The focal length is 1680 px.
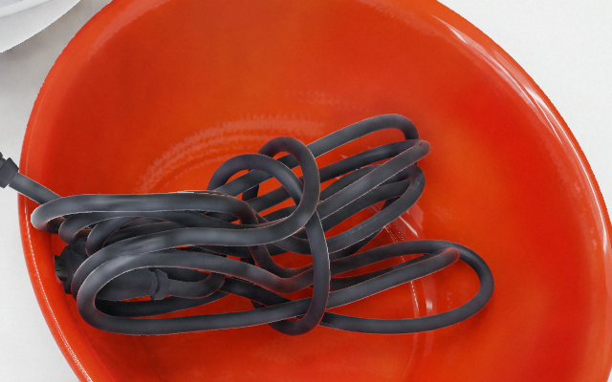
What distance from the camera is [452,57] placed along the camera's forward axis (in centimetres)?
46.9

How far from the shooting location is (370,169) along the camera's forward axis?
466mm

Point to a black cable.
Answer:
[125, 235]

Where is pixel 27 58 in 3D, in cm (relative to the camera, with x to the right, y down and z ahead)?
(-7.9, -3.7, 47.3)

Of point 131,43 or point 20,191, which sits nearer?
point 20,191

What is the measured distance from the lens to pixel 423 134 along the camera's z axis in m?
0.481

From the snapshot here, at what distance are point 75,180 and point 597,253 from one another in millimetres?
140

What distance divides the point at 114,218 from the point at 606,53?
8.99 inches

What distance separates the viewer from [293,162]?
1.419ft

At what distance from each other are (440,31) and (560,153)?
4.8cm

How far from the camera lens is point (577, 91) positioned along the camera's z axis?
1.771 feet

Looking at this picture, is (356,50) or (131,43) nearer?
(131,43)

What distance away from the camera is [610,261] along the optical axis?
1.467 feet

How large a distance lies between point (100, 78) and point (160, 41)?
0.024 m

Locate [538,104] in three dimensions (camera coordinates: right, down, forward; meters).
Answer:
(0.064, -0.024, 0.464)

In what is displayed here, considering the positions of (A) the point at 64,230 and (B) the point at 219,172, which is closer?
(A) the point at 64,230

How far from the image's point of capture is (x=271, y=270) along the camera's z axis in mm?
425

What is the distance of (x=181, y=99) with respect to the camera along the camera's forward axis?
463 mm
